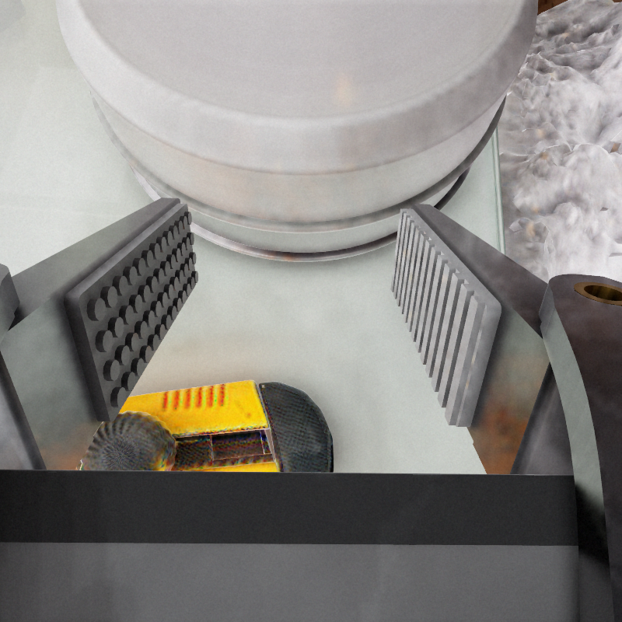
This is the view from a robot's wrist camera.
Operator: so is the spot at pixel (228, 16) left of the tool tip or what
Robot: yes
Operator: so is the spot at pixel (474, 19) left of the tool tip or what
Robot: no
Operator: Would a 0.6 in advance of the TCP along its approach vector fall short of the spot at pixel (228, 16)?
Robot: yes
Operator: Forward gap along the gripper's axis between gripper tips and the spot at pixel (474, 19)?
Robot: Approximately 33 mm.
